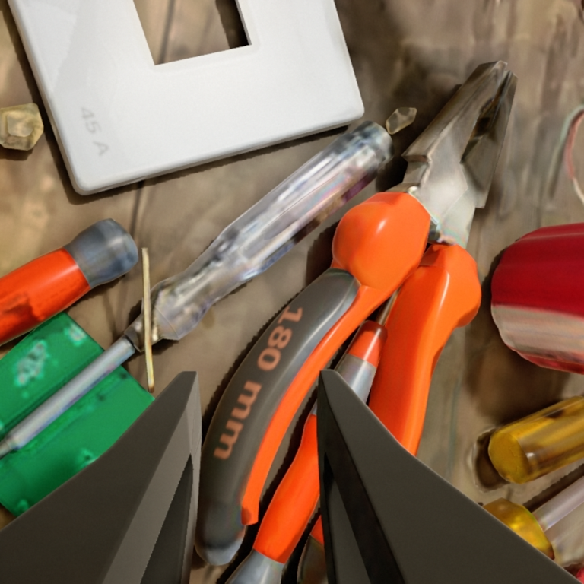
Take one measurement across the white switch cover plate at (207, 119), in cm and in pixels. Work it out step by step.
True span ~ 8.7 cm
Edge pixels: (42, 99), (338, 19)
Span in the image = sqrt((338 - 42)**2 + (99 - 19)**2) = 307 px
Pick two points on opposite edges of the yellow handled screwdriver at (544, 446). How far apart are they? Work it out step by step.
True span ~ 2.0 cm
Edge pixels: (531, 414), (555, 470)
Span in the image = sqrt((555 - 531)**2 + (470 - 414)**2) = 61 px
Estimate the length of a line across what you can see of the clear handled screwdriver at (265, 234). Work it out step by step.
True span ~ 1.6 cm
Edge pixels: (246, 210), (283, 255)
Span in the image = sqrt((283 - 246)**2 + (255 - 210)**2) = 58 px
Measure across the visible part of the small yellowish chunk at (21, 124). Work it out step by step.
True span ~ 1.1 cm
Edge pixels: (21, 104), (21, 149)
Span in the image = 149 - 104 = 45 px
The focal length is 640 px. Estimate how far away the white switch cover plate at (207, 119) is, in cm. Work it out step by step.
Distance from the camera = focal length * true span / span in the image = 640 * 8.7 / 307 = 18.1 cm
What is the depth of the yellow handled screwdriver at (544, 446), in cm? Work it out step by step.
Distance from the camera = focal length * true span / span in the image = 640 * 2.0 / 61 = 21.0 cm
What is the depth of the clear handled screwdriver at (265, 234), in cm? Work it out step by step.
Distance from the camera = focal length * true span / span in the image = 640 * 1.6 / 58 = 17.7 cm
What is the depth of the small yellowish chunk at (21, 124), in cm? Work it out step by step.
Distance from the camera = focal length * true span / span in the image = 640 * 1.1 / 45 = 15.6 cm
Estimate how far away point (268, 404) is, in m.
0.166
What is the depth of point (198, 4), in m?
0.183
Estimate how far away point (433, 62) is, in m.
0.215
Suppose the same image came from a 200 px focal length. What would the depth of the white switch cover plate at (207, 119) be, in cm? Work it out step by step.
Distance from the camera = focal length * true span / span in the image = 200 * 8.7 / 307 = 5.7 cm
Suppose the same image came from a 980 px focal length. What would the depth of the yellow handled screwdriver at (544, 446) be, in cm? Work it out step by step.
Distance from the camera = focal length * true span / span in the image = 980 * 2.0 / 61 = 32.1 cm
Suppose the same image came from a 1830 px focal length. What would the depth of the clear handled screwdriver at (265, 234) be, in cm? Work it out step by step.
Distance from the camera = focal length * true span / span in the image = 1830 * 1.6 / 58 = 50.5 cm
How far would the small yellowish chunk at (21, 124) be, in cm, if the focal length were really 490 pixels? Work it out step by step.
Distance from the camera = focal length * true span / span in the image = 490 * 1.1 / 45 = 12.0 cm
